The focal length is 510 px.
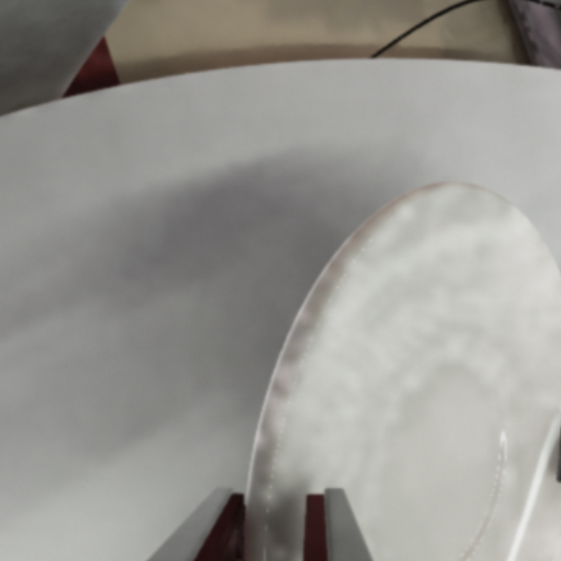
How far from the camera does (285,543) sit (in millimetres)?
76

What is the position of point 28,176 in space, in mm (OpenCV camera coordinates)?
(-55, -24, 102)

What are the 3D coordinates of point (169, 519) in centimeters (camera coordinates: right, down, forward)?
(-2.8, 5.7, 11.3)

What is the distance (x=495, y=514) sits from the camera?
5.52 inches

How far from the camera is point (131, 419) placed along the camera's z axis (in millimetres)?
111

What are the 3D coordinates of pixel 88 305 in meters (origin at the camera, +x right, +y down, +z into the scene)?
(-0.042, 0.004, 0.108)

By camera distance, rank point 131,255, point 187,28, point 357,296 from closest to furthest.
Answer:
point 357,296 → point 131,255 → point 187,28

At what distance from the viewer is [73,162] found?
109 mm

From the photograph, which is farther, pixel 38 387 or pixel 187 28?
pixel 187 28

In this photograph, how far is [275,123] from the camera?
147 mm

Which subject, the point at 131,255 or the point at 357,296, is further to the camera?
the point at 131,255

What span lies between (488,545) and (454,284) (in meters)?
0.086

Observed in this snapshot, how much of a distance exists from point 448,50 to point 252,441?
181.7 centimetres

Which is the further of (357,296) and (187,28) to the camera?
(187,28)

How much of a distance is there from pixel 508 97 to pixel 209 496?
0.261m

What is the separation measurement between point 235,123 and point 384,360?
0.076m

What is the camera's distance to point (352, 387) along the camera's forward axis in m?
0.099

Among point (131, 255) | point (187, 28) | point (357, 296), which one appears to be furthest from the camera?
point (187, 28)

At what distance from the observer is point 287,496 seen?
0.077 metres

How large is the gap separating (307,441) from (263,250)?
2.62 inches

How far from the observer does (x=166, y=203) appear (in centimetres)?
12.3

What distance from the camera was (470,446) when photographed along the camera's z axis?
135 millimetres

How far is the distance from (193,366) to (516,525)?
11.9 cm
